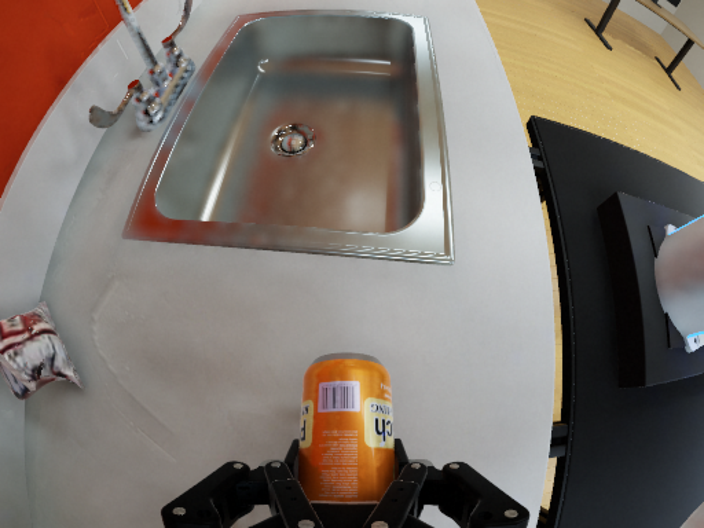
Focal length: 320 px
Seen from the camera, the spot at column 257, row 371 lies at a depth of 26 centimetres.
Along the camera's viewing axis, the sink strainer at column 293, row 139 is 48 centimetres out.
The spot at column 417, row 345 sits 27 centimetres from the camera.
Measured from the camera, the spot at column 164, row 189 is 33 centimetres away.
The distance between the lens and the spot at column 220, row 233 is 30 centimetres.
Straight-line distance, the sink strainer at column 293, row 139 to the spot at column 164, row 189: 23 centimetres.
